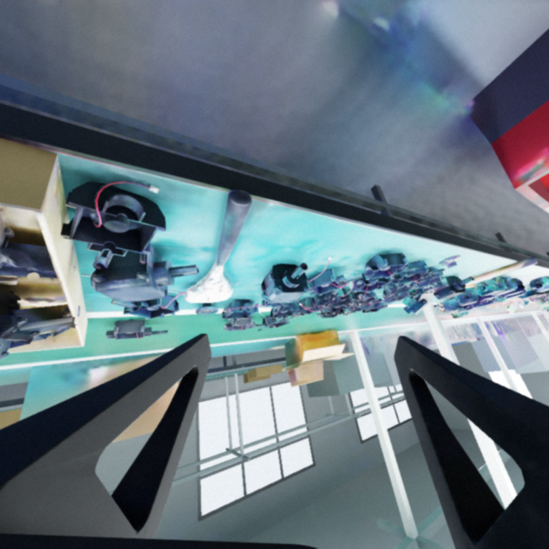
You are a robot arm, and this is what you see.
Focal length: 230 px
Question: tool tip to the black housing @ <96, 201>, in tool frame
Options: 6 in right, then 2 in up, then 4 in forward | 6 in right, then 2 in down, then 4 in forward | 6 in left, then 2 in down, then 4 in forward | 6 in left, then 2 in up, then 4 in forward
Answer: 6 in left, then 2 in up, then 4 in forward

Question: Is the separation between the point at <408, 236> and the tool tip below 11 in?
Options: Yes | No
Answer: No

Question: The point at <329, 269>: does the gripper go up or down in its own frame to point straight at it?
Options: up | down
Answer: down

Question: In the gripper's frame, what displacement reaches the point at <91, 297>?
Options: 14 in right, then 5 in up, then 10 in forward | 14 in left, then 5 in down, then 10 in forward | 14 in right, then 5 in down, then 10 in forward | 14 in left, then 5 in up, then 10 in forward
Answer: 14 in left, then 5 in down, then 10 in forward

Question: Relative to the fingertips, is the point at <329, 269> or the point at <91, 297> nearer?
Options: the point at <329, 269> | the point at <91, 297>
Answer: the point at <329, 269>

